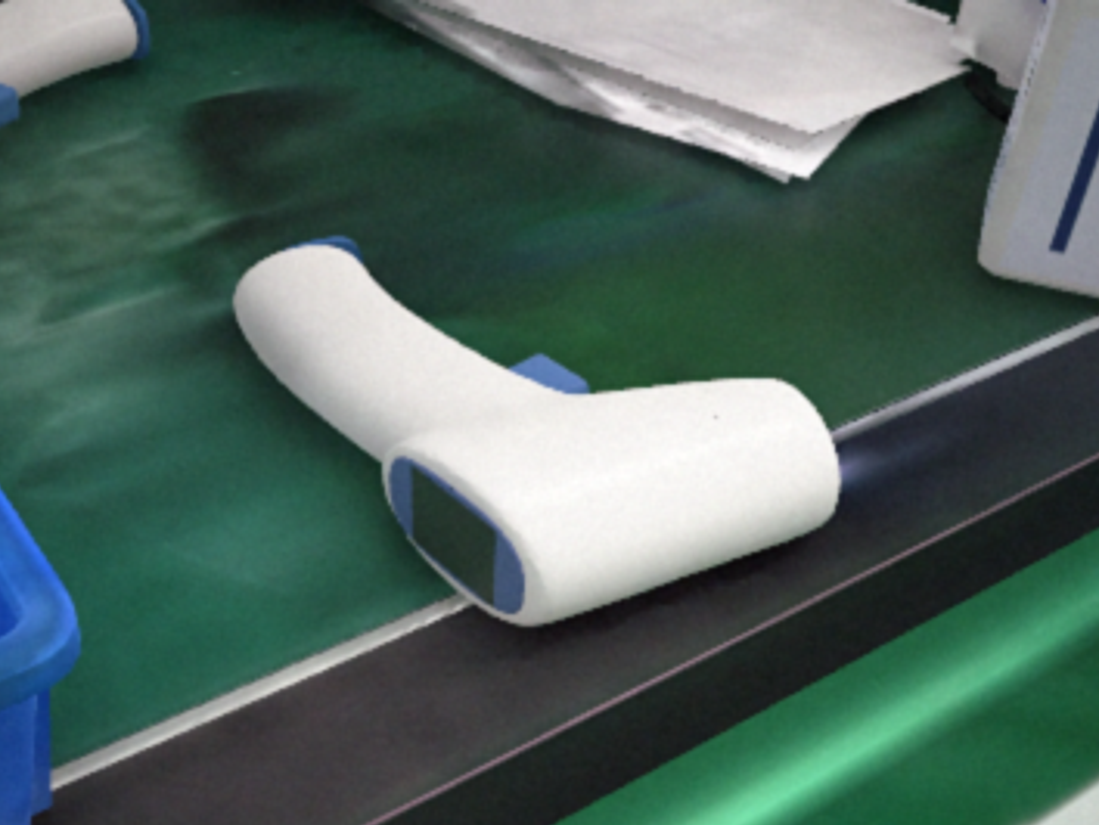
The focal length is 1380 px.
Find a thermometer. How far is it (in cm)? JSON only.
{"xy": [498, 448], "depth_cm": 28.3}
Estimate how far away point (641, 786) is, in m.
0.300
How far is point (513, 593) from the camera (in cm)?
27.6
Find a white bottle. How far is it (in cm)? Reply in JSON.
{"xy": [1091, 218], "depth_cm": 38.3}
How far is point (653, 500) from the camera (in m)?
0.278
